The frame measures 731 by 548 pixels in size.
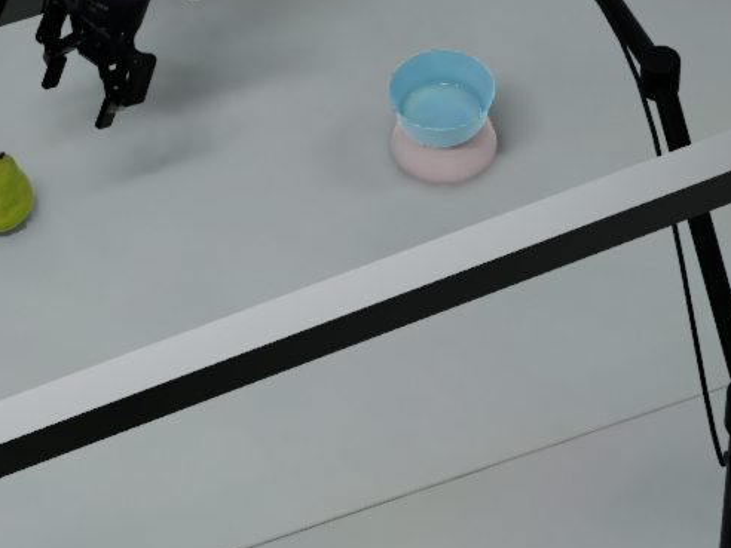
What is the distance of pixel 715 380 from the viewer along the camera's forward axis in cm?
358.1

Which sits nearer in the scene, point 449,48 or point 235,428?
point 235,428

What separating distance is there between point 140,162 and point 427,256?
1.75m

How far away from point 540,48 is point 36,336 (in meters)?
0.69

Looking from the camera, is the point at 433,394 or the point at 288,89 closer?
the point at 433,394

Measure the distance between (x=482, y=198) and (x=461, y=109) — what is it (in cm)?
10.3

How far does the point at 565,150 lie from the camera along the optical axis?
3.79m

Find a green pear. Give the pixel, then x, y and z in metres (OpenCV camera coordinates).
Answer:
(3,192), at (-0.399, -0.090, 3.693)

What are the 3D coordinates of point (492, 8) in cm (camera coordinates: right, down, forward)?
(14.9, -31.1, 392.4)

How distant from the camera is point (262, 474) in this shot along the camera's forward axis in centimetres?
352.6

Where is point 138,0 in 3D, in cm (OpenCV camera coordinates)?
(-24.1, -29.1, 356.6)

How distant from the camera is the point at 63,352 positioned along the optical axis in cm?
363.3

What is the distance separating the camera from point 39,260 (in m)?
3.71

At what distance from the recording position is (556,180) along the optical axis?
3760 millimetres

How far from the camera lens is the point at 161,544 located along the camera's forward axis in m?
3.48

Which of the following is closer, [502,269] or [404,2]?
[502,269]

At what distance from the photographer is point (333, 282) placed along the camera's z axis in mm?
2068

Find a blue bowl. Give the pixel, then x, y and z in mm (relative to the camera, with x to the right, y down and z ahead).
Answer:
(458, 100), at (104, -195, 3767)

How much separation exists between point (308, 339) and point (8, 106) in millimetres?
1854
